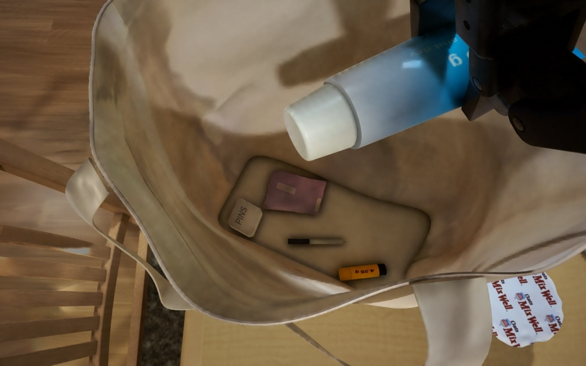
> The wooden chair seen at (110, 276) or the case seen at (246, 216): which one is farther away from the camera?
That's the wooden chair.
> camera to the pen seen at (303, 241) distance pls
Depth: 47.6 cm.
> how far away is the pink pouch seen at (290, 188) from the camera in this shot
Its depth is about 49.7 cm.
> Please give distance of the pink pouch seen at (290, 188) from the spot at (544, 56).
I get 40.7 cm.
